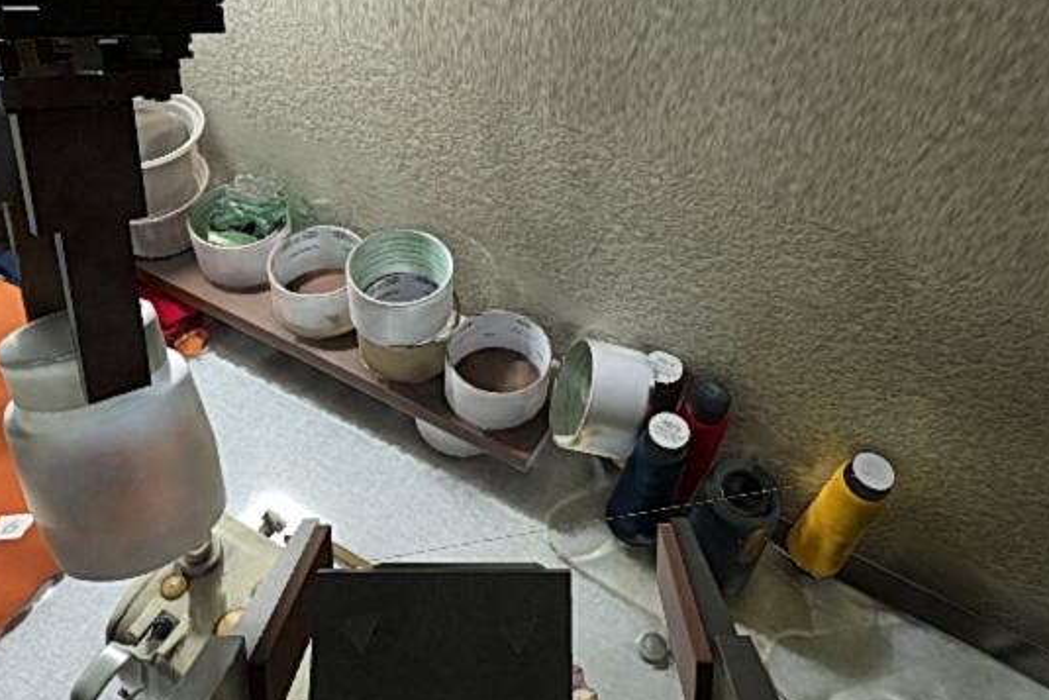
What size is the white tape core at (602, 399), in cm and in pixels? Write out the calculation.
Real span ≈ 8.0 cm
Edge pixels: (589, 452), (616, 345)
Span in the image = √((616 - 589)² + (452 - 345)²) = 110 px
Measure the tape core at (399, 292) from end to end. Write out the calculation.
Real span ≈ 9.2 cm
Edge pixels: (399, 229), (399, 344)
Span in the image = 344 - 229 = 115 px
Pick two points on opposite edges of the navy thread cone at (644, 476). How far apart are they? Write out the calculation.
Real span ≈ 4.3 cm
Edge pixels: (623, 466), (677, 492)
Span in the image = √((677 - 623)² + (492 - 466)²) = 60 px
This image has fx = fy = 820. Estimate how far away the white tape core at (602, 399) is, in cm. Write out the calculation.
Distance from the camera = focal length × real span / span in the image = 820 × 8.0 / 110 = 59.6 cm
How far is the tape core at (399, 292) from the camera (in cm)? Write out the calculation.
Distance from the camera = focal length × real span / span in the image = 820 × 9.2 / 115 = 65.6 cm
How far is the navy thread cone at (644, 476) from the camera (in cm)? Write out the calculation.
Distance from the camera = focal length × real span / span in the image = 820 × 4.3 / 60 = 58.8 cm
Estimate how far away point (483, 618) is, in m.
0.085
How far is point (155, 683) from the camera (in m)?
0.368
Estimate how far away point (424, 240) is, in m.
0.649
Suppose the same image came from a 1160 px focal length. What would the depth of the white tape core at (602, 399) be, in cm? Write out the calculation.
Distance from the camera = focal length × real span / span in the image = 1160 × 8.0 / 110 = 84.4 cm
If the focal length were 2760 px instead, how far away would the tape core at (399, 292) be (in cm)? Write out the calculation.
Distance from the camera = focal length × real span / span in the image = 2760 × 9.2 / 115 = 220.8 cm
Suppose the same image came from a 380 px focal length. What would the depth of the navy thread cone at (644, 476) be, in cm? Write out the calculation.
Distance from the camera = focal length × real span / span in the image = 380 × 4.3 / 60 = 27.2 cm
